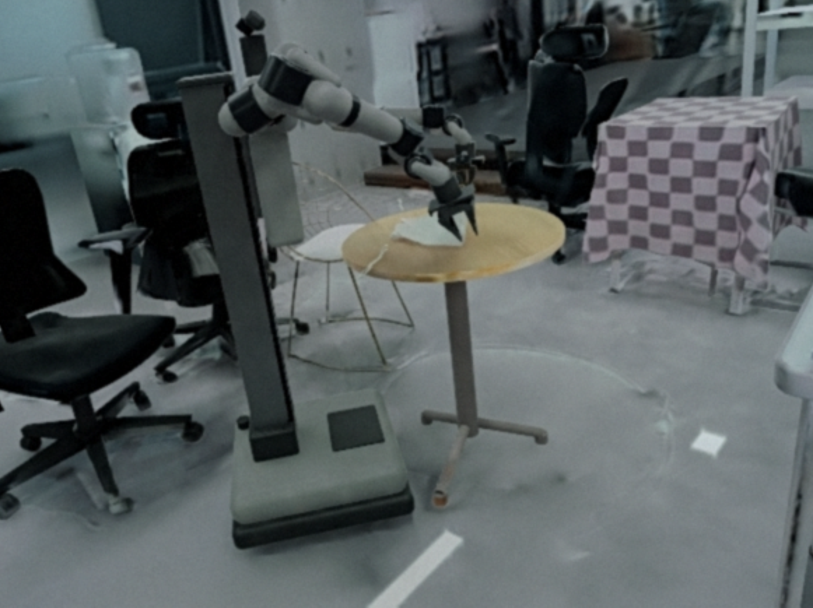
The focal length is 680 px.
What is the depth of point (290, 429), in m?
1.87
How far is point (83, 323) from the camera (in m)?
2.36
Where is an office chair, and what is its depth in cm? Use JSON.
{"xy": [547, 148], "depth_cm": 341.7}
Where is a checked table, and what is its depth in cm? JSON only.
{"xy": [696, 204], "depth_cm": 274.5}
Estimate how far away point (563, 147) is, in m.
3.36
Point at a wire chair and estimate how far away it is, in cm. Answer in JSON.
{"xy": [322, 248], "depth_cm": 269.4}
